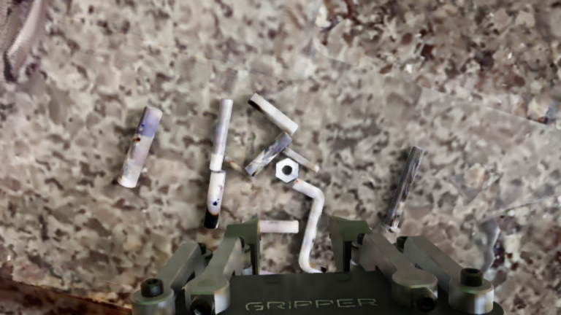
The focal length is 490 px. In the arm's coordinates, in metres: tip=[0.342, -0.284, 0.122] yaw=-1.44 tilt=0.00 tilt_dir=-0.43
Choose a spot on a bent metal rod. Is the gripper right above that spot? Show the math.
Bent metal rod: pixel (309, 235)
Where the gripper would land: (289, 198)
Offset right in the picture: about 0.010 m
Offset up in the picture: about -0.021 m
Picture right, in the arm's axes = (cos(yaw), sin(yaw)) = (cos(-1.44), sin(-1.44)) = (0.130, -0.991)
Picture up, in the arm's axes = (-sin(yaw), cos(yaw)) = (0.991, 0.130)
Move = offset right * picture right + offset up * picture up = 0.010 * (0.130, -0.991) + (-0.021) * (0.991, 0.130) = (-0.020, -0.013) m
New position = tip + move = (0.342, -0.284) + (-0.020, -0.013) = (0.322, -0.297) m
Length of the move = sqrt((-0.020)^2 + (-0.013)^2) = 0.024 m
Lined up (within 0.02 m)? 0.024 >= 0.02, so no
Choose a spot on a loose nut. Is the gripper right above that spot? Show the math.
Loose nut: pixel (294, 165)
Where the gripper would land: (289, 198)
Offset right in the picture: about 0.003 m
Offset up in the picture: about 0.019 m
Picture right, in the arm's axes = (cos(yaw), sin(yaw)) = (cos(-1.44), sin(-1.44)) = (0.130, -0.991)
Picture up, in the arm's axes = (-sin(yaw), cos(yaw)) = (0.991, 0.130)
Move = offset right * picture right + offset up * picture up = 0.003 * (0.130, -0.991) + 0.019 * (0.991, 0.130) = (0.019, -0.001) m
New position = tip + move = (0.342, -0.284) + (0.019, -0.001) = (0.361, -0.285) m
Length of the move = sqrt(0.019^2 + (-0.001)^2) = 0.019 m
Lined up (within 0.02 m)? 0.019 < 0.02, so yes
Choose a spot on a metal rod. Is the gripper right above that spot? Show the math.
Metal rod: pixel (280, 117)
Where the gripper would land: (289, 198)
Offset right in the picture: about -0.004 m
Offset up in the picture: about 0.046 m
Picture right, in the arm's axes = (cos(yaw), sin(yaw)) = (cos(-1.44), sin(-1.44)) = (0.130, -0.991)
Picture up, in the arm's axes = (-sin(yaw), cos(yaw)) = (0.991, 0.130)
Move = offset right * picture right + offset up * picture up = -0.004 * (0.130, -0.991) + 0.046 * (0.991, 0.130) = (0.045, 0.010) m
New position = tip + move = (0.342, -0.284) + (0.045, 0.010) = (0.387, -0.274) m
Length of the move = sqrt(0.045^2 + 0.010^2) = 0.046 m
Lined up (within 0.02 m)? 0.046 >= 0.02, so no
